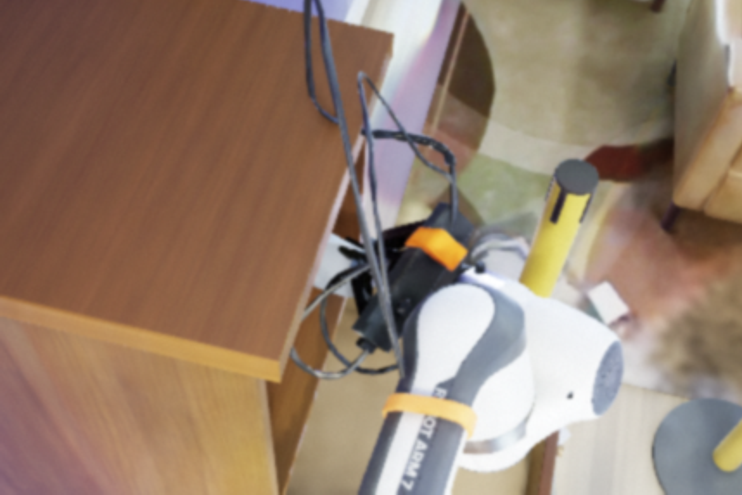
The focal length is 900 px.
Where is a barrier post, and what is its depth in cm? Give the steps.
Location: (540, 267)
Opposite edges: (539, 220), (575, 233)
Span in the image = sqrt((575 - 539)^2 + (233 - 220)^2) = 38 px
Physical span: about 6.5 cm
Depth = focal length * physical span / span in the image = 900 * 6.5 / 38 = 153.9 cm
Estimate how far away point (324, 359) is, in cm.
109.6
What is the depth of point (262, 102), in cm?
81.3
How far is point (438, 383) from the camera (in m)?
0.68
